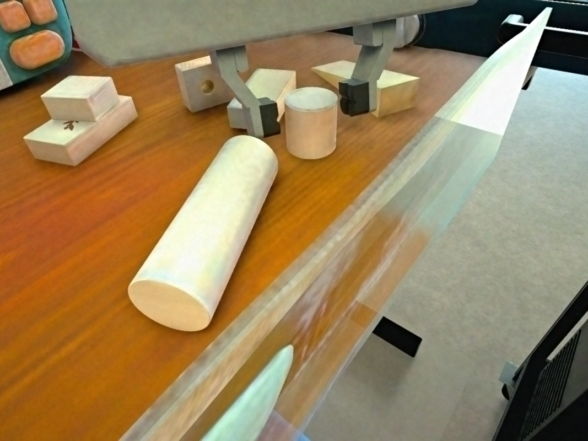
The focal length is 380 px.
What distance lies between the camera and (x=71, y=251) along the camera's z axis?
17.2 cm

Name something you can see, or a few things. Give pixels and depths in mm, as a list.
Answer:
- rectangular wooden block [63, 98]: 220 mm
- long wooden cylinder [191, 244]: 132 mm
- short wooden cylinder [306, 116]: 199 mm
- flat block [56, 136]: 217 mm

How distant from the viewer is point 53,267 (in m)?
0.166

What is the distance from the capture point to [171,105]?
0.273m

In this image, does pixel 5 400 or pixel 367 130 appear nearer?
pixel 5 400

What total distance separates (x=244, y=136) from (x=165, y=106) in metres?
0.121

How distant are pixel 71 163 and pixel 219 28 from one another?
0.403 feet

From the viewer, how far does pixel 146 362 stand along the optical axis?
132 mm

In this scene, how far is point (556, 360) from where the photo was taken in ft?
1.882

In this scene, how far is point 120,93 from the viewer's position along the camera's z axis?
291 mm

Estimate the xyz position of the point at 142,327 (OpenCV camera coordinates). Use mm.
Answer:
(-56, 40, 142)

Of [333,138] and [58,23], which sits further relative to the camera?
[58,23]

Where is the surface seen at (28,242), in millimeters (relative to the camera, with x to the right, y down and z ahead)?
(-123, 10, 177)

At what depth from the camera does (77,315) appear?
14.7 centimetres

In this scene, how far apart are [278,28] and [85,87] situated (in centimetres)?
13.1

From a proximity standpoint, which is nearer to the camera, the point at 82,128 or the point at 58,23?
the point at 82,128

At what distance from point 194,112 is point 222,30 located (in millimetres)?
109

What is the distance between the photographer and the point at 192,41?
16.1cm
